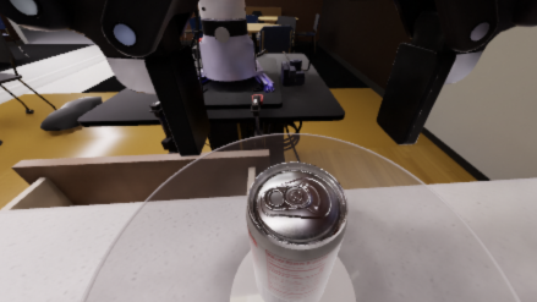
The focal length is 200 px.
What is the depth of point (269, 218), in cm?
9.8
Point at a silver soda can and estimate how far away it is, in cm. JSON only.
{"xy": [290, 269], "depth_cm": 9.4}
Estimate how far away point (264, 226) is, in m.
0.097
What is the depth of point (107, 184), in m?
0.365
